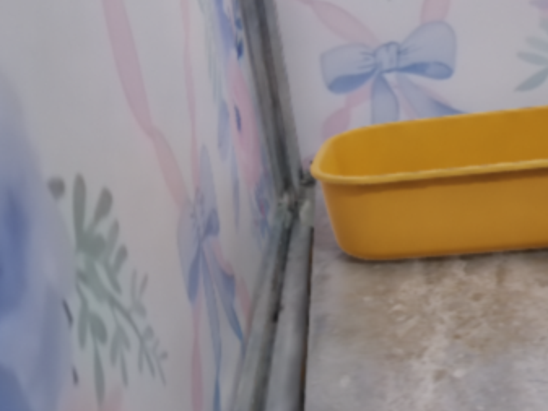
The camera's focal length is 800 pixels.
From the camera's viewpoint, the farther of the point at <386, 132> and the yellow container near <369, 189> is the point at <386, 132>.
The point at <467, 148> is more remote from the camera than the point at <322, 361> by 22 cm.
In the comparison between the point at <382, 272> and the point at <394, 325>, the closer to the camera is the point at <394, 325>.
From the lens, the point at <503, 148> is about 65 cm away.
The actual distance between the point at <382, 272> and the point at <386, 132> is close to 17 cm.
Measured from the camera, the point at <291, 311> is 60 cm away.
